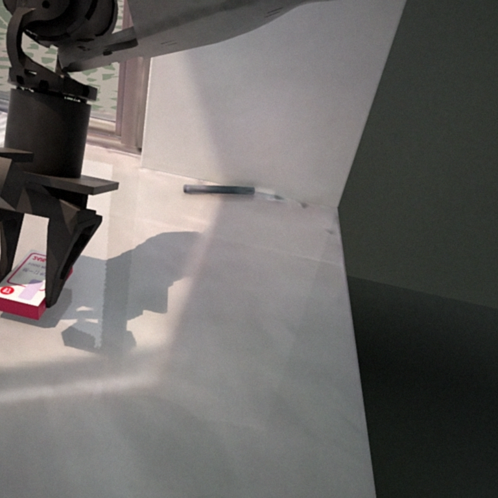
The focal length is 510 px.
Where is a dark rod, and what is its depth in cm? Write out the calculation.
Pixel: (189, 189)
Edge pixels: (182, 188), (254, 190)
Size in the image = sqrt((254 - 182)**2 + (190 - 188)**2) = 72 px
True size ~ 9.3 cm
Distance = focal length * true size / size in the image = 510 * 9.3 / 72 = 65.9 cm
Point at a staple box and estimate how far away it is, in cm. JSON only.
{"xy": [26, 299], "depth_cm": 37.7}
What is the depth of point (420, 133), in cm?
163.5
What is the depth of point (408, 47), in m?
1.523
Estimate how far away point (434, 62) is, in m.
1.528
